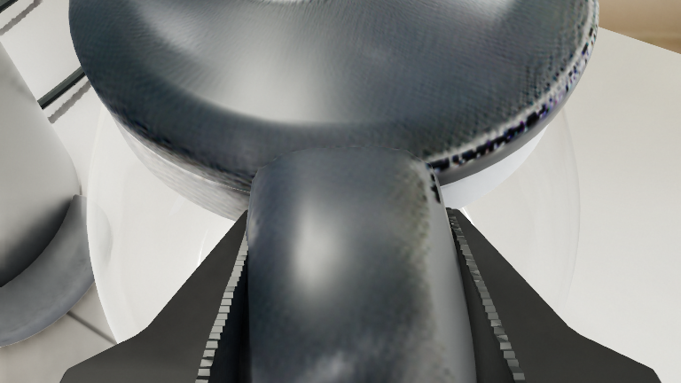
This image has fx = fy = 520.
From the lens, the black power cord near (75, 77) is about 300 mm away.
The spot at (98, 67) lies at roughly 81 mm from the camera.
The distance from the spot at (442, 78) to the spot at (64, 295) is 217 mm.
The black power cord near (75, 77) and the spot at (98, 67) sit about 252 mm from each other.
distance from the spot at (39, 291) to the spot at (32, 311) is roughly 9 mm
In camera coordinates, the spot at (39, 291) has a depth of 230 mm.
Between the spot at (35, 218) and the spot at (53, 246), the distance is 21 mm.
